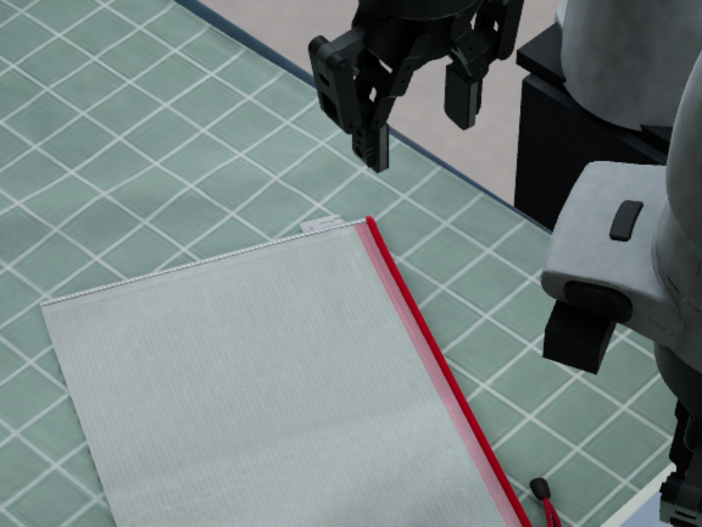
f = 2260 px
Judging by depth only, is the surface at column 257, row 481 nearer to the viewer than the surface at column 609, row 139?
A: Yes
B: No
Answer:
A
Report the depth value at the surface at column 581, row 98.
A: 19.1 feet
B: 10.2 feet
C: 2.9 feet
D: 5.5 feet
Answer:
D
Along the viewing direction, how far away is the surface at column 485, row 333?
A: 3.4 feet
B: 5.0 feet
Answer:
B
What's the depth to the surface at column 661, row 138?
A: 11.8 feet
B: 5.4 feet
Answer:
B
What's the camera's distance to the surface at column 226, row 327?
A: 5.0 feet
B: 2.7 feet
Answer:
A
